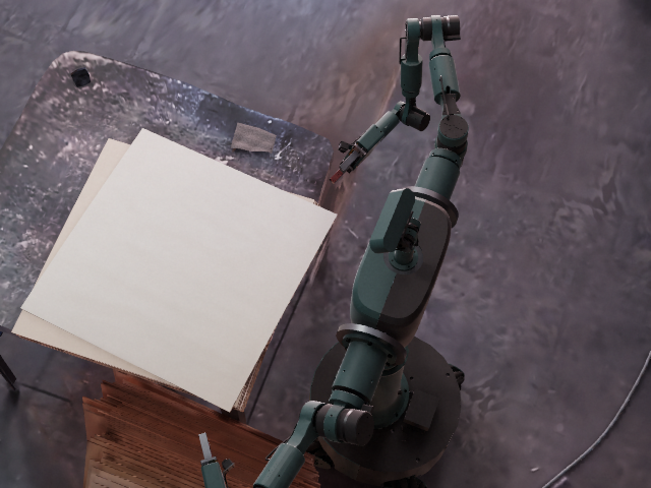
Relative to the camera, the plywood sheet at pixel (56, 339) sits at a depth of 2.43 m.
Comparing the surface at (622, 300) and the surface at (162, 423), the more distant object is the surface at (622, 300).
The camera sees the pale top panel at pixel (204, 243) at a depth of 2.55 m.
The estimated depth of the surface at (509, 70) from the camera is 3.98 m.
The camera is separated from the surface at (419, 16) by 4.09 m.
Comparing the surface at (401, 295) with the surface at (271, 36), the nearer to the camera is the surface at (401, 295).
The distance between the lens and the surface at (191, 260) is 2.52 m.
